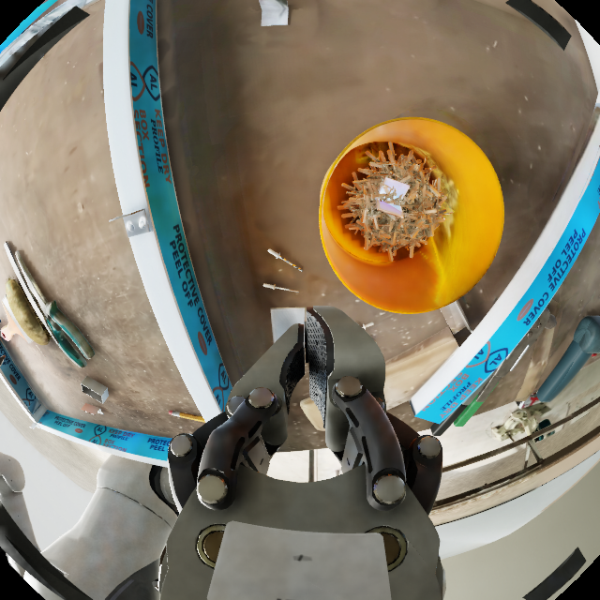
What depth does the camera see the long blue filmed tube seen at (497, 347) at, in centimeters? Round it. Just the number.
22
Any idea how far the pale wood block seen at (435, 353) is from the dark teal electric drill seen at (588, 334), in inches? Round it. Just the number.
11
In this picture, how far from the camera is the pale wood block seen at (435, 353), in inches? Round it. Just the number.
11
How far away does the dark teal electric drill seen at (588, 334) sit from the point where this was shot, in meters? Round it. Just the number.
0.23
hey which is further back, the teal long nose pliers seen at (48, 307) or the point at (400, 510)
teal long nose pliers seen at (48, 307)
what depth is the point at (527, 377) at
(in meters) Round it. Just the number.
0.31
